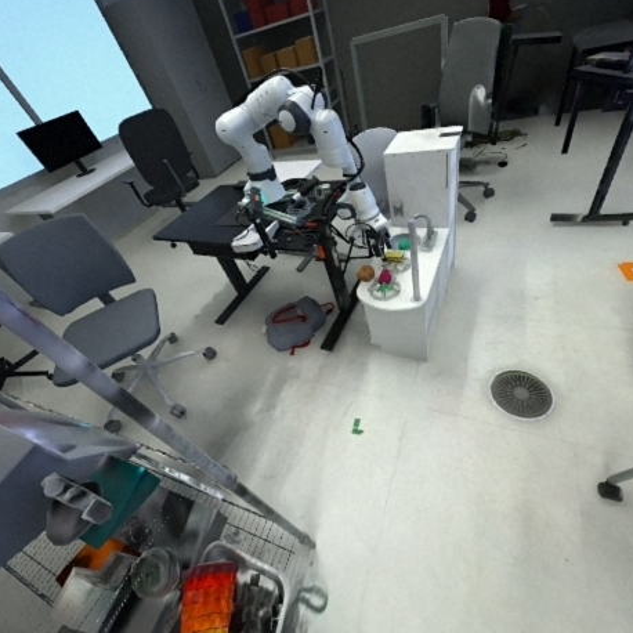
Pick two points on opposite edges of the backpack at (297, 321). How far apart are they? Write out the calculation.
Physical size ≈ 29.1 cm
Endpoints: (279, 308), (316, 335)
Size in pixels = sqrt((316 - 279)^2 + (335 - 308)^2) = 46 px
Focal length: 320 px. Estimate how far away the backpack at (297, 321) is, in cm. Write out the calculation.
Distance = focal length * physical size / size in pixels = 320 * 29.1 / 46 = 202.4 cm
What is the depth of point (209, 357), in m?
1.89
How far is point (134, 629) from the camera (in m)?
0.85
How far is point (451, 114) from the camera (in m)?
2.27
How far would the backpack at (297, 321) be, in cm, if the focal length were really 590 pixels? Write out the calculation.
Distance = focal length * physical size / size in pixels = 590 * 29.1 / 46 = 373.2 cm
